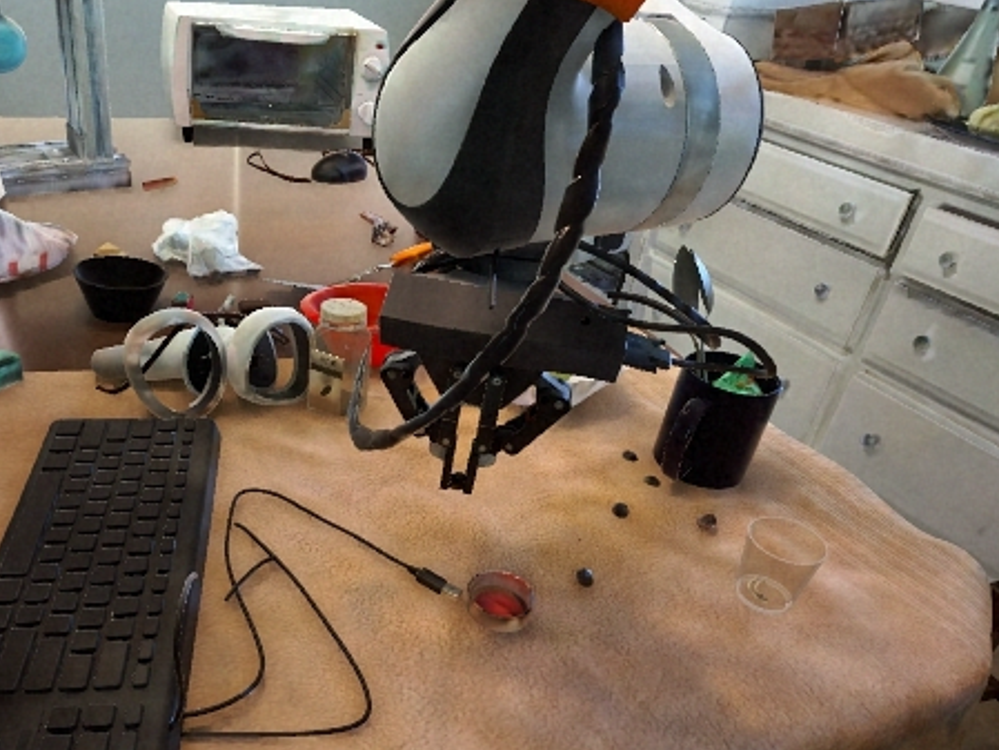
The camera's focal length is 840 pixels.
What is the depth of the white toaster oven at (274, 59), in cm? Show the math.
Real span ~ 22.3 cm
Edge pixels: (270, 130), (277, 7)
Apparent span = sqrt((277 - 270)**2 + (130 - 7)**2) = 123 px
Distance from the camera = focal length * real span / apparent span = 840 * 22.3 / 123 = 152.3 cm
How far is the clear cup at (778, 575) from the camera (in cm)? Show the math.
Real span ~ 6.8 cm
Edge pixels: (770, 614), (792, 520)
Apparent span = sqrt((792 - 770)**2 + (614 - 520)**2) = 97 px
Distance from the camera = focal length * real span / apparent span = 840 * 6.8 / 97 = 58.9 cm
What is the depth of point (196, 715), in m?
0.468
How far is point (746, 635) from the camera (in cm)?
58.2
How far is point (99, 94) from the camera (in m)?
1.149
